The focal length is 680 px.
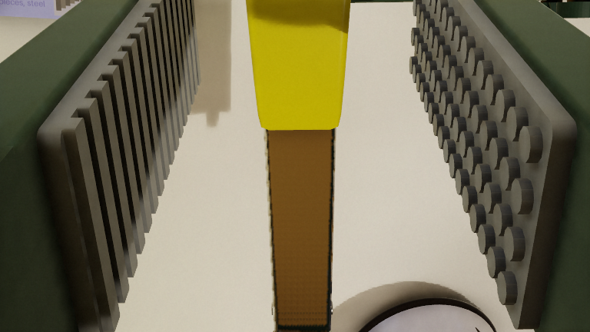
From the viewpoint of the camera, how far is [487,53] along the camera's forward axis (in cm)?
7.3

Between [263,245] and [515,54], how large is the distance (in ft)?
0.792

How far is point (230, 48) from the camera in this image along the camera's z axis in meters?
0.258

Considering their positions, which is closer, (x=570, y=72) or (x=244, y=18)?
(x=570, y=72)

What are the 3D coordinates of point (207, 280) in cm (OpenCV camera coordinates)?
(-3.9, 5.2, 30.7)

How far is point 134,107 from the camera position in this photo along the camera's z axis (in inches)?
2.93

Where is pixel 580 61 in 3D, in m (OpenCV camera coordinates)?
(0.027, -0.010, 0.063)

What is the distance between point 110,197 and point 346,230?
0.245 metres

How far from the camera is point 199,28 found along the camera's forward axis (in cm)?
25.3

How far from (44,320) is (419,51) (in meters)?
0.075

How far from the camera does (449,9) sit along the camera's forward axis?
0.089m

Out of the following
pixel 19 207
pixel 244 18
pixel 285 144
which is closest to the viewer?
pixel 19 207

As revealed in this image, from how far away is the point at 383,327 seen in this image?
1.056 feet

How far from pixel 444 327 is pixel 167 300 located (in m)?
0.127

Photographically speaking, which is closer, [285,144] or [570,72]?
[570,72]

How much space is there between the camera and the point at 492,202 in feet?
0.224

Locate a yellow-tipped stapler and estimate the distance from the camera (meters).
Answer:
[300, 78], 0.133 meters

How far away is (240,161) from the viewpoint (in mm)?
281
